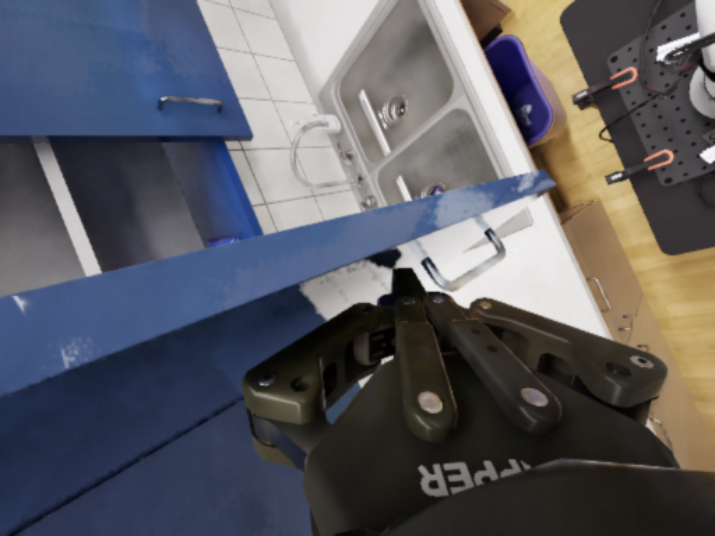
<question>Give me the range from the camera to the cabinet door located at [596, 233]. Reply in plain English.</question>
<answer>The range from the camera to the cabinet door located at [596, 233] is 1.100 m.</answer>
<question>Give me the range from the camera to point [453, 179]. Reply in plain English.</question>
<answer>The range from the camera to point [453, 179] is 1.067 m.</answer>
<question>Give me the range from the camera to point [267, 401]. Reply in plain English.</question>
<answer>The range from the camera to point [267, 401] is 0.079 m.</answer>
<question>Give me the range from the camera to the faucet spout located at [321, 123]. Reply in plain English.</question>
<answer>The range from the camera to the faucet spout located at [321, 123] is 0.962 m.</answer>
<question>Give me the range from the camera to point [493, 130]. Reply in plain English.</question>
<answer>The range from the camera to point [493, 130] is 0.809 m.</answer>
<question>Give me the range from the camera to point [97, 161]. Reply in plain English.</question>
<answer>The range from the camera to point [97, 161] is 0.742 m.</answer>
